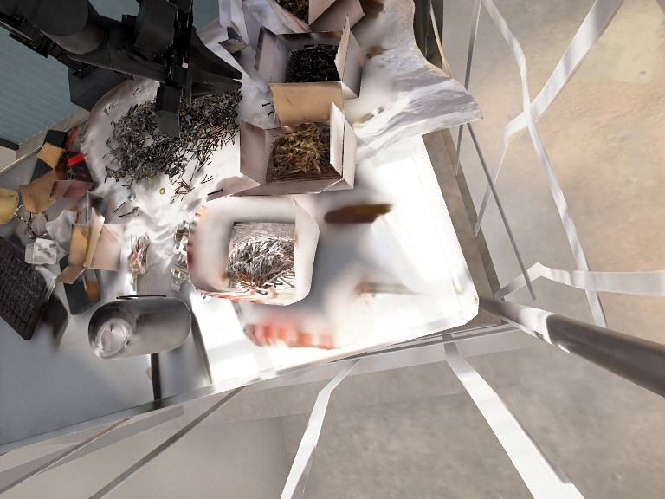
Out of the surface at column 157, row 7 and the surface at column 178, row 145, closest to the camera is the surface at column 157, row 7.
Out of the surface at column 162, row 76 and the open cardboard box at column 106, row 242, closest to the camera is the surface at column 162, row 76.
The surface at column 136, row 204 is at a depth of 61.7 centimeters.
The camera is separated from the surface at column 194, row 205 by 56.5 centimeters.
